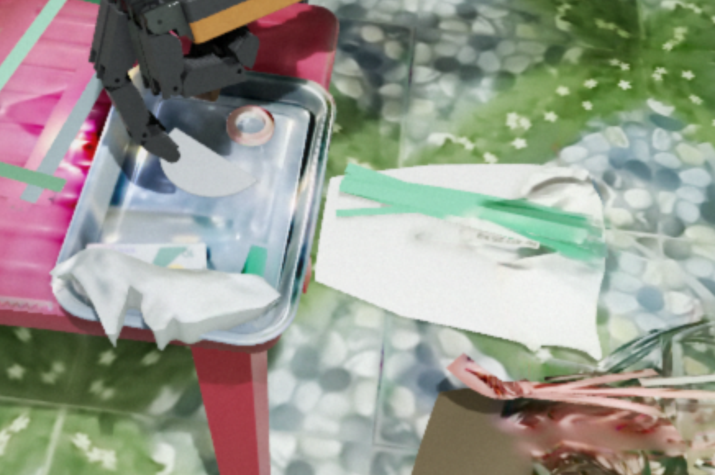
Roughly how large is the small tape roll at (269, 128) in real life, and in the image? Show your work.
Physical size ≈ 4.6 cm
Edges: (226, 125), (275, 125)
Size in the image = 275 - 226 = 49 px
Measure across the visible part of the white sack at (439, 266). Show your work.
Physical size ≈ 39.6 cm
Edges: (321, 229), (595, 315)
Size in the image = sqrt((595 - 321)^2 + (315 - 229)^2) = 287 px
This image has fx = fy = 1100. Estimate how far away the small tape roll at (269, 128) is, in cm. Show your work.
Distance = focal length * physical size / size in the image = 1100 * 4.6 / 49 = 103.3 cm
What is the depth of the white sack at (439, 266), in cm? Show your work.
Distance = focal length * physical size / size in the image = 1100 * 39.6 / 287 = 151.8 cm
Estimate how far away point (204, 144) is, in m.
1.026
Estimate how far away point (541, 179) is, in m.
1.620
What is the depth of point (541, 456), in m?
1.308
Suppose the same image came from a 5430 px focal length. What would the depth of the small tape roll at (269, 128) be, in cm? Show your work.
Distance = focal length * physical size / size in the image = 5430 * 4.6 / 49 = 509.8 cm
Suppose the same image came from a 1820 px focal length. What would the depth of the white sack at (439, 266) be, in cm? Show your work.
Distance = focal length * physical size / size in the image = 1820 * 39.6 / 287 = 251.1 cm
